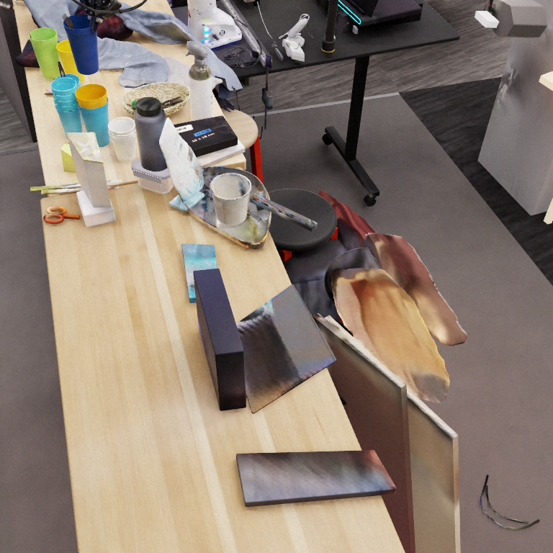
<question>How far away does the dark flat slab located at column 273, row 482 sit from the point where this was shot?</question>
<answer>1.43 meters.</answer>
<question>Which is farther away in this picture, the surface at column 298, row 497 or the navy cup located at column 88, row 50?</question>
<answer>The navy cup located at column 88, row 50.</answer>
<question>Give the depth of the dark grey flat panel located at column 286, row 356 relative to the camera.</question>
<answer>1.67 meters.</answer>
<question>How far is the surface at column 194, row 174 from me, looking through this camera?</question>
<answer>1.99 meters.</answer>
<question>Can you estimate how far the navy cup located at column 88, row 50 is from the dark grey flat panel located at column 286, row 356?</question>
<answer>1.07 meters.</answer>
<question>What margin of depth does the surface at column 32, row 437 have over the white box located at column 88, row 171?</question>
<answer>0.73 meters.</answer>
